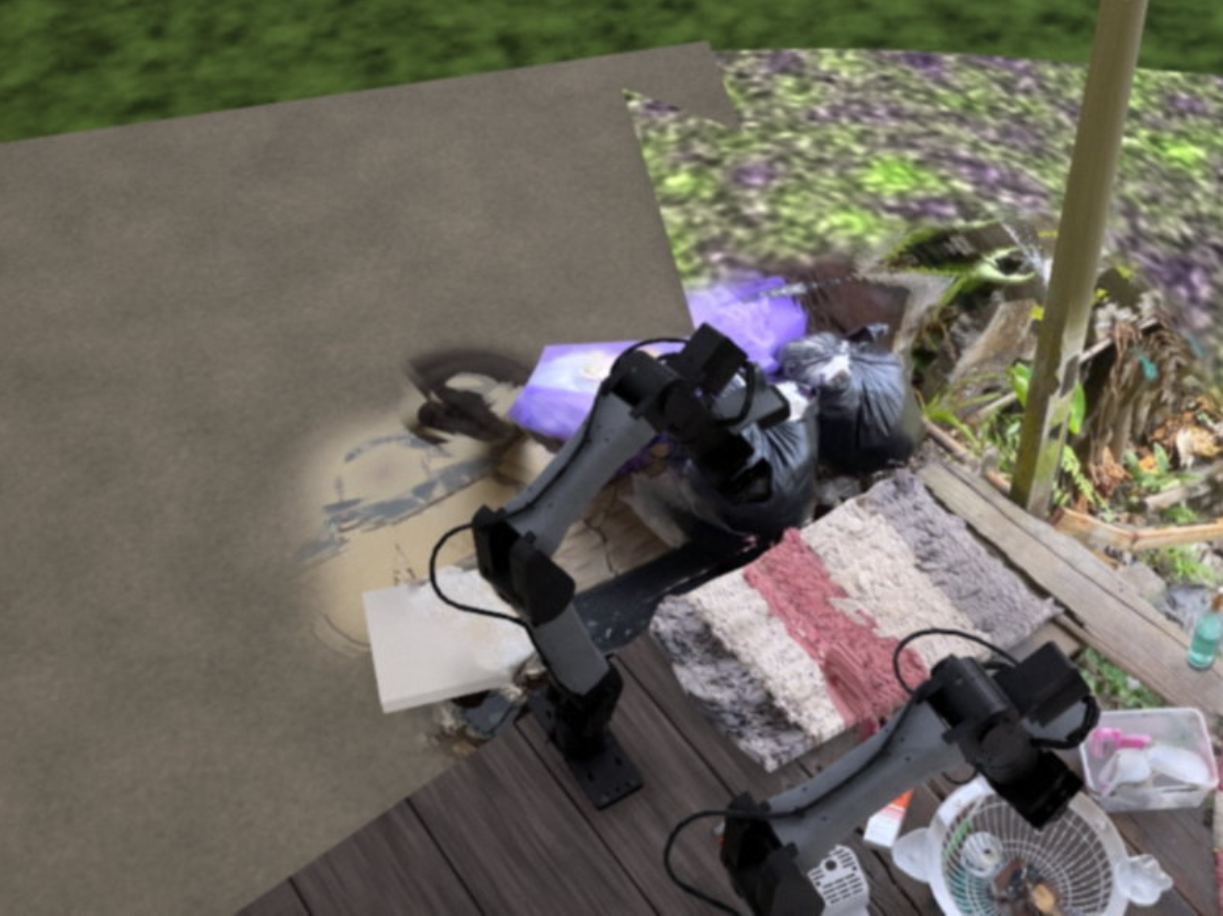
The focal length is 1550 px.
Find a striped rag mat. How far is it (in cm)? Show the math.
Location: (826, 610)
Edges: (690, 702), (980, 542)
Size in the image = √((980 - 690)² + (702 - 542)²) = 331 px
Physical size ≈ 47.7 cm
Depth = focal length × physical size / size in the image = 1550 × 47.7 / 331 = 223.4 cm
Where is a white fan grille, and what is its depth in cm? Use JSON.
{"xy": [1140, 877], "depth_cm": 176.3}
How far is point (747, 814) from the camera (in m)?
1.390
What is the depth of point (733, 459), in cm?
180.6
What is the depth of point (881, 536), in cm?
221.2
